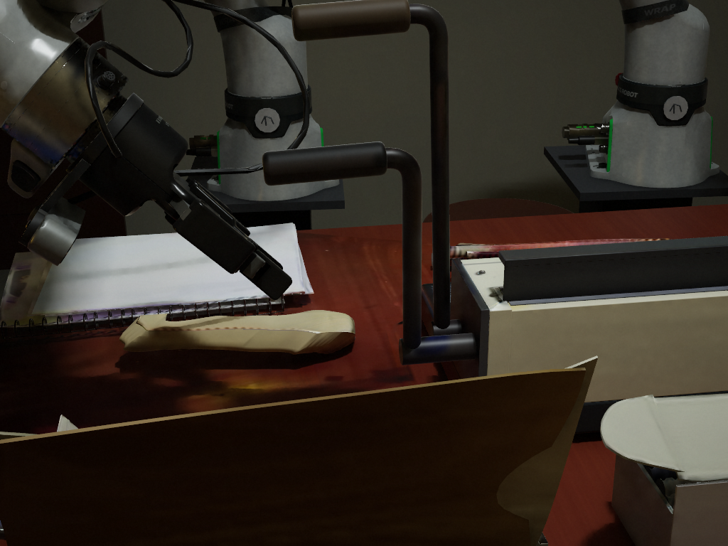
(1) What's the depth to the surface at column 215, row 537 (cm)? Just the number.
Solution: 52.9
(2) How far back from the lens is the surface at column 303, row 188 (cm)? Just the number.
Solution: 141.4
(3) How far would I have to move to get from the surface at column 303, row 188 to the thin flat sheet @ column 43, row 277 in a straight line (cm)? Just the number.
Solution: 41.0
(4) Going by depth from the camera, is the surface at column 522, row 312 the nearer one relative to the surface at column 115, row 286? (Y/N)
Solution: Y
